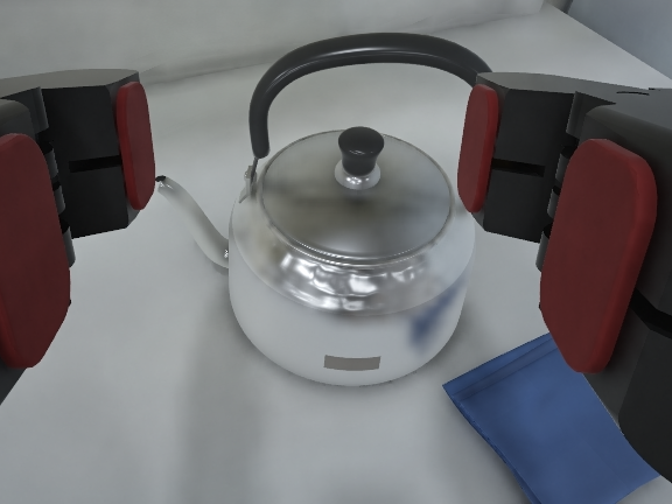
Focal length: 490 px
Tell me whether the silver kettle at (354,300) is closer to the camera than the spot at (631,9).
Yep.
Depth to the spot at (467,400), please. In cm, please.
29.8
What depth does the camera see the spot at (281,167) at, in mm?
291
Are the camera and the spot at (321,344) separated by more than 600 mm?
Nope.
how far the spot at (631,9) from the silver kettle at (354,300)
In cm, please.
59.1
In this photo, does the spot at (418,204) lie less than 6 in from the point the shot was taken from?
Nope.
